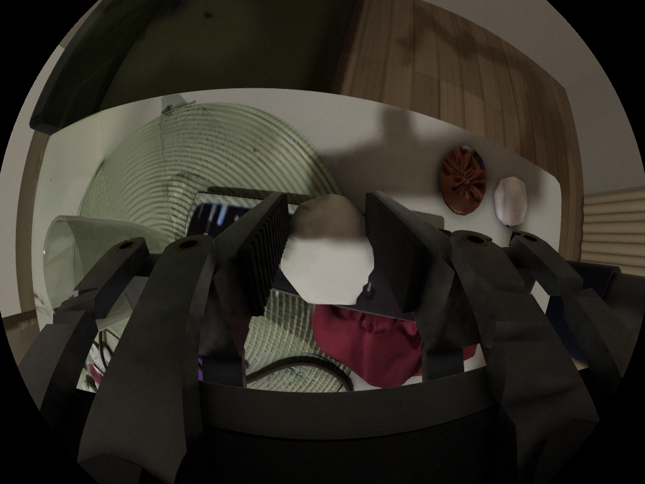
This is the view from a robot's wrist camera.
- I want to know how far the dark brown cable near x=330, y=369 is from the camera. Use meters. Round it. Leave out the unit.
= 0.18
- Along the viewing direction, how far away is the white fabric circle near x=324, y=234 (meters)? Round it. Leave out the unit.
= 0.11
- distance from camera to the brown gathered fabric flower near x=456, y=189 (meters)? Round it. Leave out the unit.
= 0.17
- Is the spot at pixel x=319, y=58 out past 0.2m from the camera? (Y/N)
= Y
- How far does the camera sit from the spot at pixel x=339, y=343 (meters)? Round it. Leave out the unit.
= 0.17
